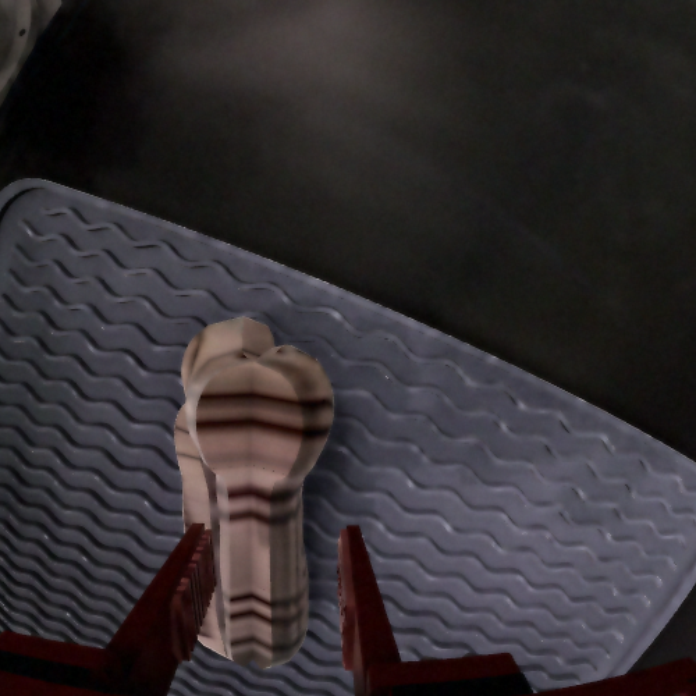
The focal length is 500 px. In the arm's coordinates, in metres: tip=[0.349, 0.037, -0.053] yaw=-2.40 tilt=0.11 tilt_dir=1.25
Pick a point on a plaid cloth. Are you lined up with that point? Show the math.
Plaid cloth: at (235, 425)
Spot straight below the gripper: (285, 527)
Offset right in the picture ~ -0.015 m
Offset up in the picture ~ 0.038 m
Picture right, in the arm's axes = (cos(yaw), sin(yaw)) = (cos(-2.40), sin(-2.40)) = (-0.737, -0.675)
Picture up, in the arm's axes = (-sin(yaw), cos(yaw)) = (0.675, -0.737)
Move = offset right * picture right + offset up * picture up = -0.015 * (-0.737, -0.675) + 0.038 * (0.675, -0.737) = (0.037, -0.018) m
Goal = tip + move = (0.349, 0.037) + (0.037, -0.018) = (0.386, 0.019) m
Distance to move = sqrt(0.037**2 + (-0.018)**2) = 0.041 m
Lined up (within 0.02 m)? 0.041 >= 0.02, so no
